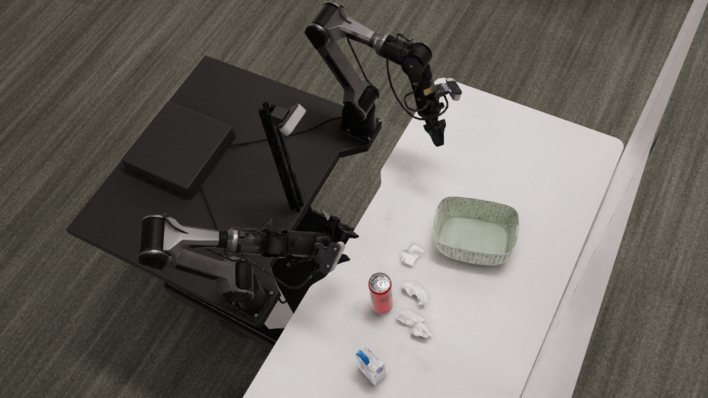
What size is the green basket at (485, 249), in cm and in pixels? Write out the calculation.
Actual size ≈ 21.8 cm
Opposite edges: (433, 224), (517, 238)
Size in pixels = √((517 − 433)² + (238 − 224)²) = 85 px
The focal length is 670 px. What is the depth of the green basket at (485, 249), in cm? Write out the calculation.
Distance = focal length × actual size / size in pixels = 670 × 21.8 / 85 = 171.8 cm
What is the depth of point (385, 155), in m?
2.884
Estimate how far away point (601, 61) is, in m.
3.051
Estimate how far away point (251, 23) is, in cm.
335.0
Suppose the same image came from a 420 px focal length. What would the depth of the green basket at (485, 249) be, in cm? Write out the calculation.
Distance = focal length × actual size / size in pixels = 420 × 21.8 / 85 = 107.7 cm
